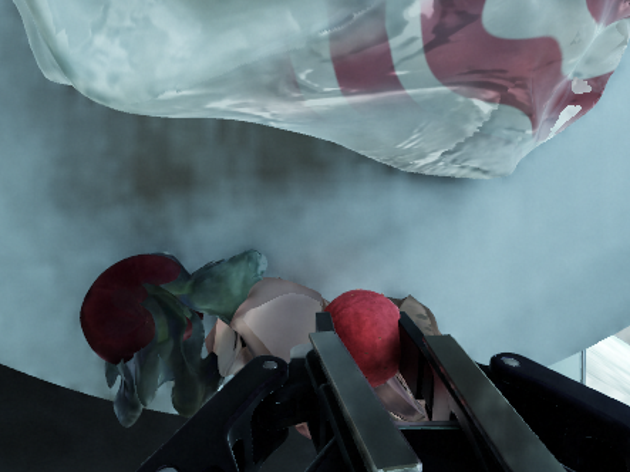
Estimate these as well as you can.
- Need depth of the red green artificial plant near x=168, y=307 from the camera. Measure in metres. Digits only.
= 0.227
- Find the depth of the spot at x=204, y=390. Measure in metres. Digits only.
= 0.246
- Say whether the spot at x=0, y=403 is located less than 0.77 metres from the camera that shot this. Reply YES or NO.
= NO
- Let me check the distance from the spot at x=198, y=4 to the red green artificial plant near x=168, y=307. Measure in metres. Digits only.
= 0.186
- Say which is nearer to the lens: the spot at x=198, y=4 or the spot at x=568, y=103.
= spot at x=198, y=4
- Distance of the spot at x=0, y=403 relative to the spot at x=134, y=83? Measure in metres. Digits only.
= 1.668
